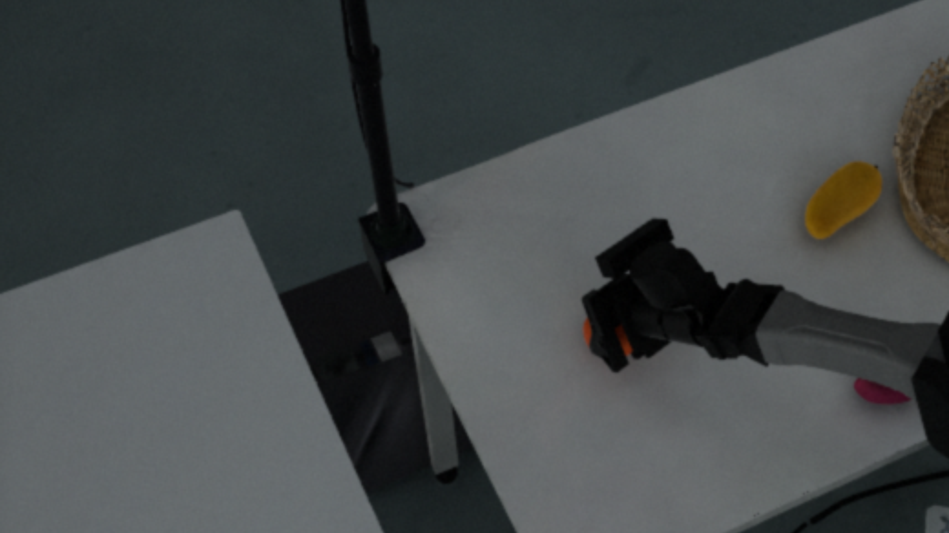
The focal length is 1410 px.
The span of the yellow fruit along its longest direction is 12 cm.
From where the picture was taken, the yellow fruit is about 179 cm away.
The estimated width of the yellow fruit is 6 cm.
